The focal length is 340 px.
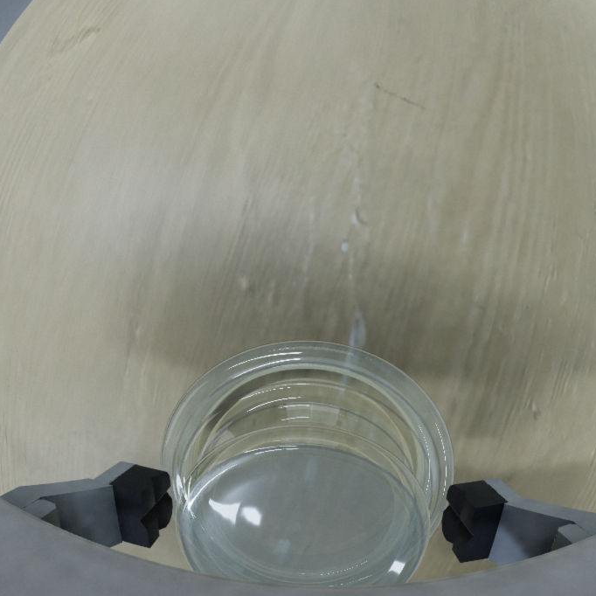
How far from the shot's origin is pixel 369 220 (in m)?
0.111

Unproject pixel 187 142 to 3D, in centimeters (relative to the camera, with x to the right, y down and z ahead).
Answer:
(-4.3, -6.0, 11.7)

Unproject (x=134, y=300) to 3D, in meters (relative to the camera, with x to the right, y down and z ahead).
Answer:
(-0.060, 0.001, 0.114)

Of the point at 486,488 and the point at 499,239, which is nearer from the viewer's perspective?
the point at 486,488

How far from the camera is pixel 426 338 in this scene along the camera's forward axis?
0.108 metres

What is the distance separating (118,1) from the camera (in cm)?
12.8

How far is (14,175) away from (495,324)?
0.756 ft

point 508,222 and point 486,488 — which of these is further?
point 508,222

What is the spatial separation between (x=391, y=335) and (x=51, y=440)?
0.492 feet

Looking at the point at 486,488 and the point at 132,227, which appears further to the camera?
the point at 132,227

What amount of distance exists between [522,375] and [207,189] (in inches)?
5.33

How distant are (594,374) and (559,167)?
3.58 inches

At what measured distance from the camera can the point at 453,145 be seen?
11.1 centimetres

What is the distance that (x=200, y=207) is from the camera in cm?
11.5

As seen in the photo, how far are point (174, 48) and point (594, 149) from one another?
208mm

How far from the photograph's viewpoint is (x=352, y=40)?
0.382 ft

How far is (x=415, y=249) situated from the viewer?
11.0cm

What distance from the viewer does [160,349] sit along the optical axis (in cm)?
11.3

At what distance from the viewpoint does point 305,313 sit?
111mm

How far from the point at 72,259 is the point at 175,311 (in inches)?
2.14

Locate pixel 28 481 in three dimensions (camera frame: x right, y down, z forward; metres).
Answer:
(-0.136, 0.091, 0.113)
